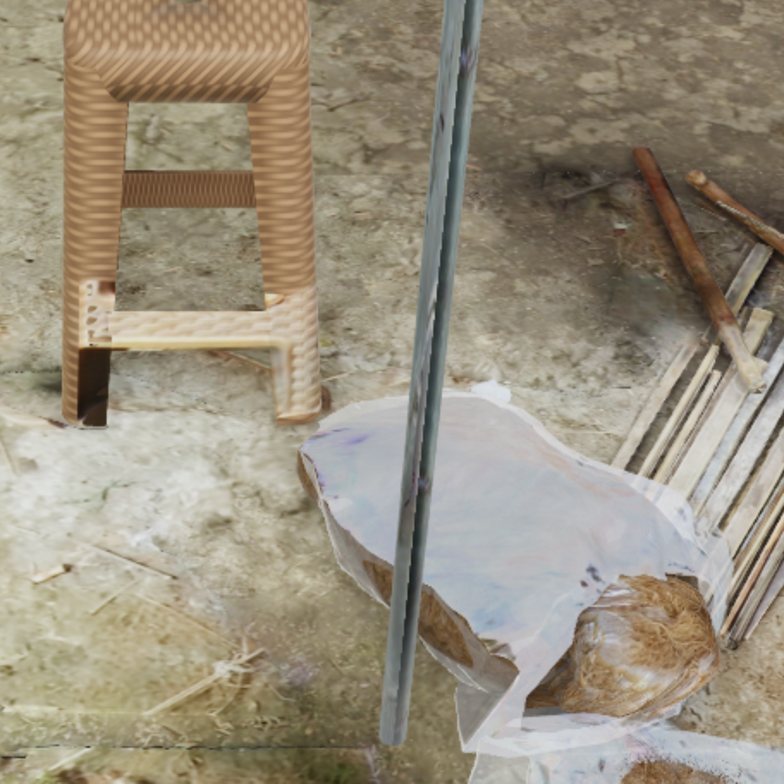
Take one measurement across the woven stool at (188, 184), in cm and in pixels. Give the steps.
Actual size ≈ 24.3 cm
Endpoints: (64, 184), (312, 184)
Size in the image = 312 - 64 = 248 px
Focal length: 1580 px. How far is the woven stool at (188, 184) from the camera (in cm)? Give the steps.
Depth = focal length * actual size / size in the image = 1580 * 24.3 / 248 = 154.8 cm
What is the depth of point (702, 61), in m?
2.403
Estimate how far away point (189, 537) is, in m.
1.593
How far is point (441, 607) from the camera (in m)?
1.410
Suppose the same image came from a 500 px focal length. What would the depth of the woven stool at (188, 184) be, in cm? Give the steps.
Depth = focal length * actual size / size in the image = 500 * 24.3 / 248 = 49.0 cm
